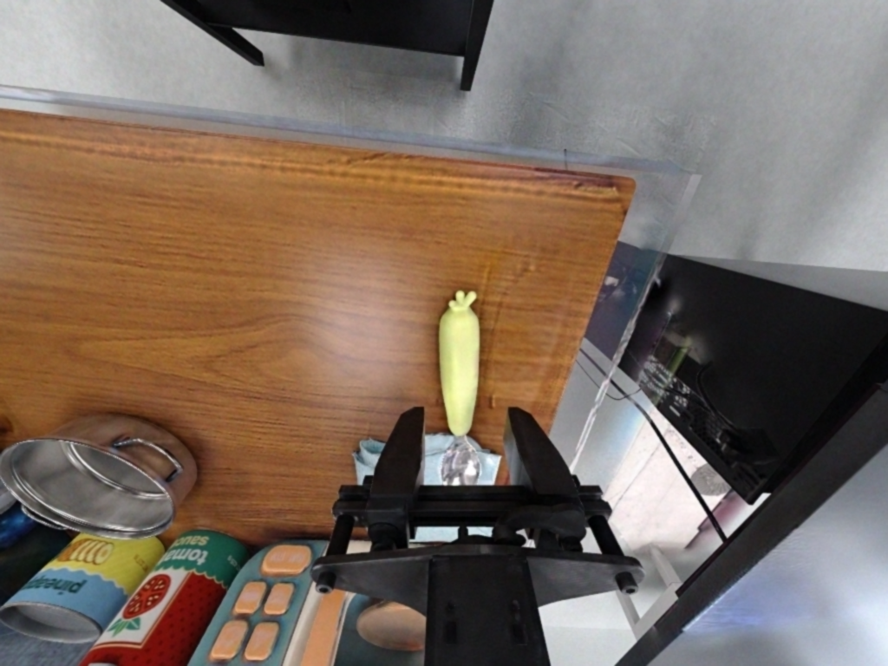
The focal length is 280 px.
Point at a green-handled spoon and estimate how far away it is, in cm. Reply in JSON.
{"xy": [452, 358], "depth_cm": 15.9}
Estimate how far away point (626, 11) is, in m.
0.595
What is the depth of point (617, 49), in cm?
62.1
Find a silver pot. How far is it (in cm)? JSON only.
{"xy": [94, 486], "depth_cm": 21.5}
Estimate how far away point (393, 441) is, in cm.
12.0
